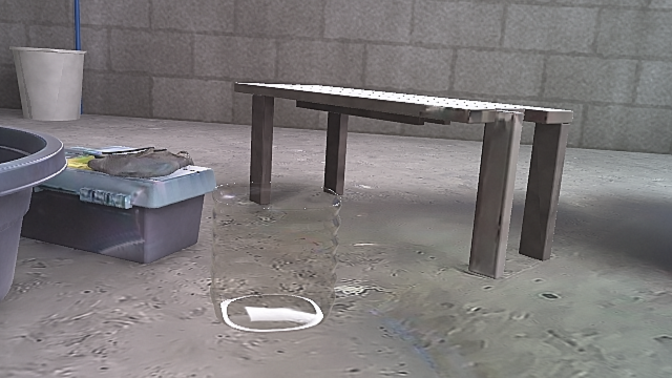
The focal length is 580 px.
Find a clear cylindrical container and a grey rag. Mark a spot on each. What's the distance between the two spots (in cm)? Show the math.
Clear cylindrical container: at (250, 266), depth ≈ 61.7 cm
Grey rag: at (133, 163), depth ≈ 82.8 cm
Offset across the image ≈ 23.1 cm
Depth offset = 82.8 − 61.7 = 21.1 cm
Total distance = √(offset across the image² + depth offset²) = √(23.1² + 21.1²) = 31.3 cm
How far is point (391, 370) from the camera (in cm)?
58.7
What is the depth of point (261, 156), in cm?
121.7
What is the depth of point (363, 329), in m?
0.676
